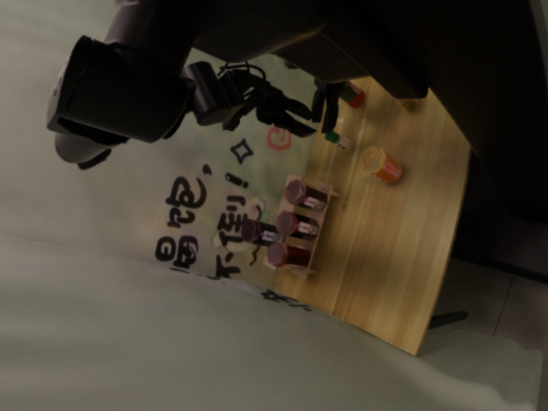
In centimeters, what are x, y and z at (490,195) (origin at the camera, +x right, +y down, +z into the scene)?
(84.4, -4.8, 107.2)

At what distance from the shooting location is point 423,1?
243 millimetres

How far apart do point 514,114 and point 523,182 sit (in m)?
0.354

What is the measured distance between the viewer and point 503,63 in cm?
27.5

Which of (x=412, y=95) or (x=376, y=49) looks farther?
(x=412, y=95)

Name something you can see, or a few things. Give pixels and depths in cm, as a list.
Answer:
- orange jar (392,165): 79.1 cm
- dark jam jar (308,232): 91.3 cm

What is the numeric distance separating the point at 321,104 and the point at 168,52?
64.3 centimetres

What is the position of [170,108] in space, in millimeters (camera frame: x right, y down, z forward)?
(-109, -101, 318)

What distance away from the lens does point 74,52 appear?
235 millimetres

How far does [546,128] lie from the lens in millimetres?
353

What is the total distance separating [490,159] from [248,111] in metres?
0.560

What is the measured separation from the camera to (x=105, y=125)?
11.63 inches

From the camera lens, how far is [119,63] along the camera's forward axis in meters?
0.271

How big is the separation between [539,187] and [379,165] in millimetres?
410

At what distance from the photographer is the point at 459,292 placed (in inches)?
49.61

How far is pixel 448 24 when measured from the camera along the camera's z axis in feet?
0.851

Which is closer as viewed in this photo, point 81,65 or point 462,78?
point 81,65
